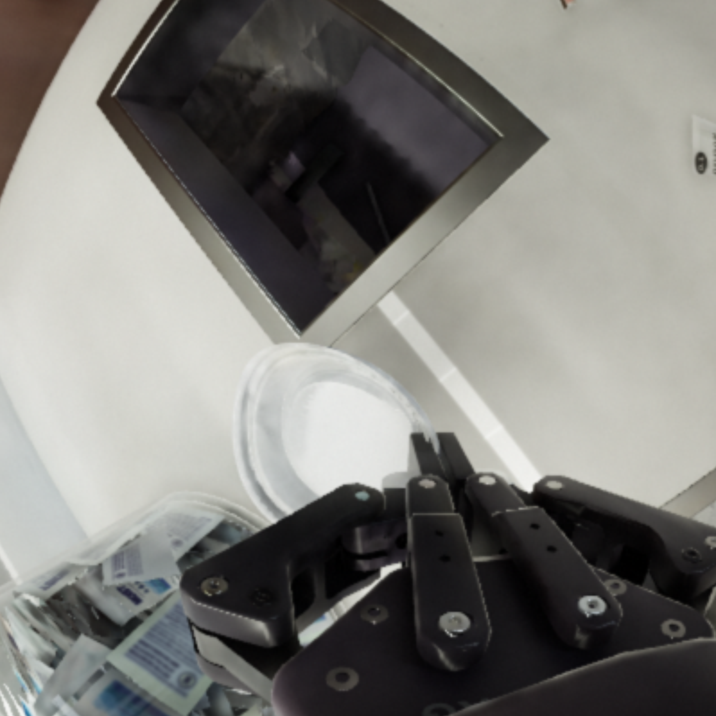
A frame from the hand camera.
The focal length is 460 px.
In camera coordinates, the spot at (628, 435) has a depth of 8 inches.
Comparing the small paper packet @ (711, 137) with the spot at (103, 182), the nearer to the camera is the small paper packet @ (711, 137).
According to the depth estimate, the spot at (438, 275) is 9 inches from the camera.
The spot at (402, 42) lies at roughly 8 inches from the camera.
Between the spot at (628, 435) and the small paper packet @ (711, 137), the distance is 6 inches.
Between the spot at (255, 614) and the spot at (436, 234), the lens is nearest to the spot at (255, 614).
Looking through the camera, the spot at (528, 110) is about 8 inches away.
